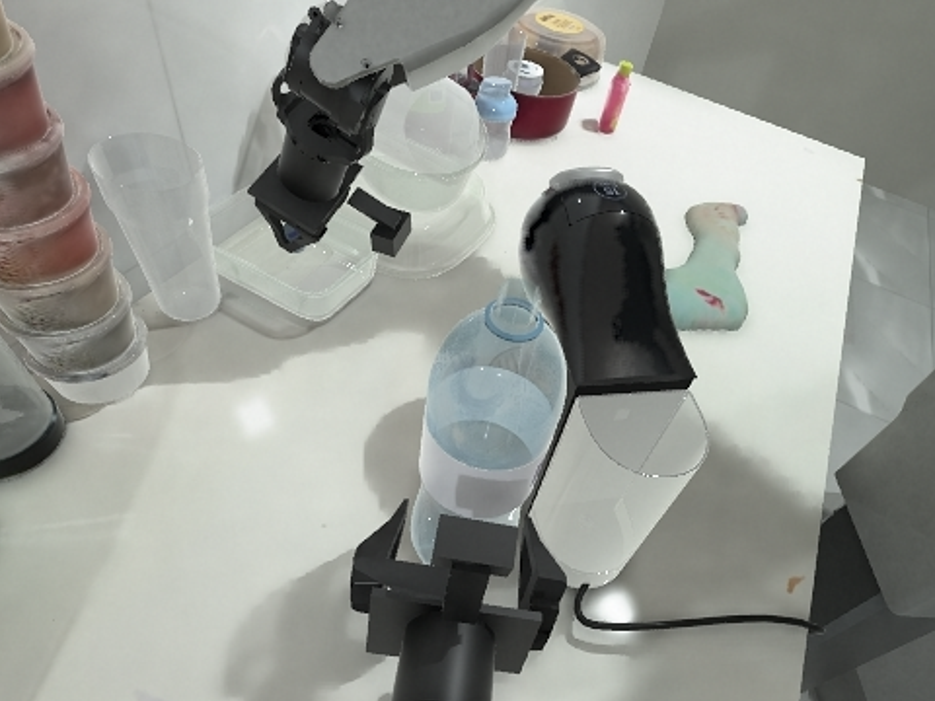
[request] Width of the clear tall glass at pixel (164, 170) please.
[reply] Approx. 7.8 centimetres
[request] Need the farther of the clear tall glass at pixel (164, 170) and the blue water bottle at pixel (484, 452) from the camera.
[reply] The clear tall glass
